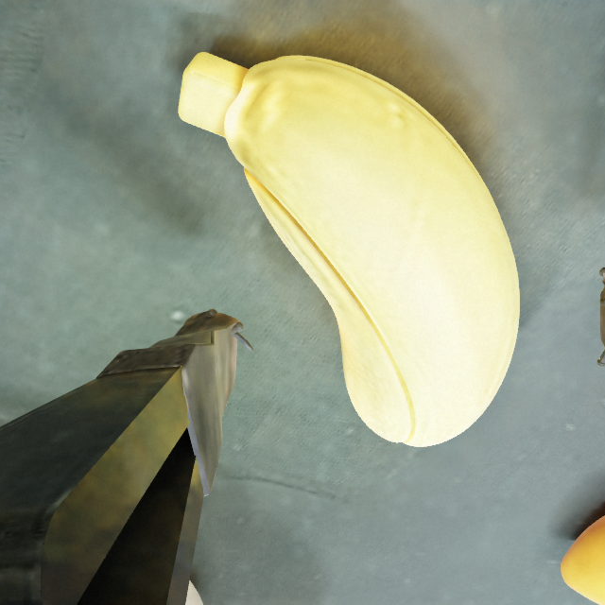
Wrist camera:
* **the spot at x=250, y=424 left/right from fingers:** 3.8 cm left
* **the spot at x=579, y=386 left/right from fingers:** 4.1 cm right
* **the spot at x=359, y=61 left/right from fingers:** 1.0 cm left
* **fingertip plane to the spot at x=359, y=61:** 1.3 cm
